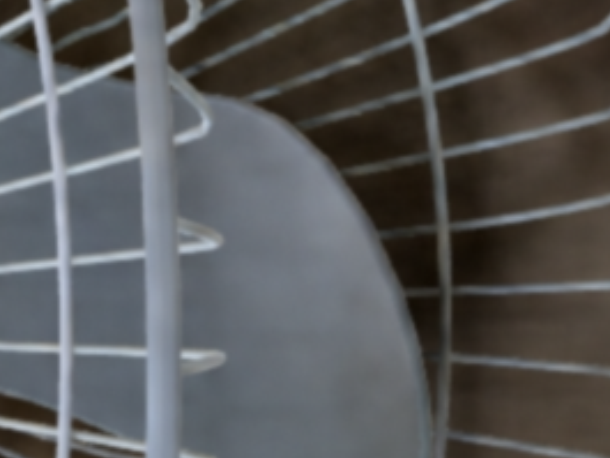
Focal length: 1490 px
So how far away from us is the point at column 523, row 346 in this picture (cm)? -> Around 20.9 centimeters.
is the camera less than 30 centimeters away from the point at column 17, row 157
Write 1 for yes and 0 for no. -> 1
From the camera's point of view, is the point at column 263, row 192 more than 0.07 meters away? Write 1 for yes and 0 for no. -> 1
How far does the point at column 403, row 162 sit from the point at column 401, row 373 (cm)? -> They're about 4.3 centimeters apart.
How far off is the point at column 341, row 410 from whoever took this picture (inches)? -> Looks like 6.9 inches.
